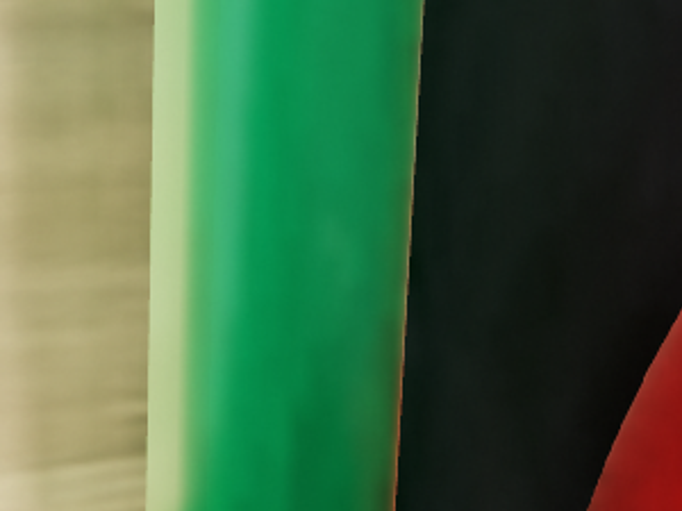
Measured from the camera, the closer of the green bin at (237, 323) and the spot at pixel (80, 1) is the green bin at (237, 323).
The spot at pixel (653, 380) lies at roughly 8.6 centimeters from the camera.
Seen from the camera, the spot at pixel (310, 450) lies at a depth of 7.7 centimeters.
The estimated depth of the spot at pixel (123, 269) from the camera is 13.8 centimeters.
